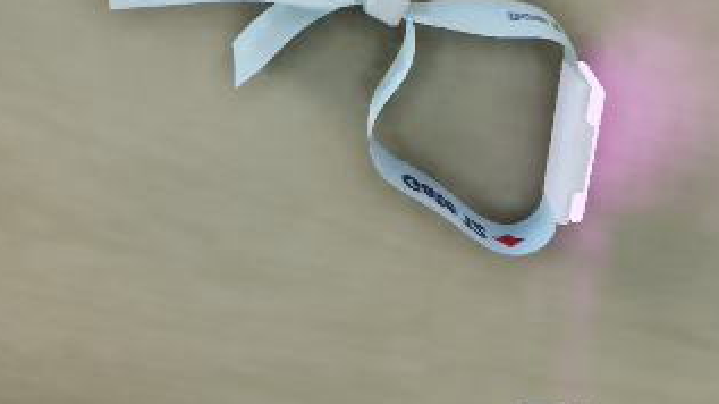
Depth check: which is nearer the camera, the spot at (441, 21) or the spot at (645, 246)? the spot at (441, 21)
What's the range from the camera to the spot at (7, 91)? 10.3 in
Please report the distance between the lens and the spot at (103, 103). 10.4 in
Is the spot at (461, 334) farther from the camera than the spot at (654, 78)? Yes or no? yes
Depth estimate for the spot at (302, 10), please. 9.4 in
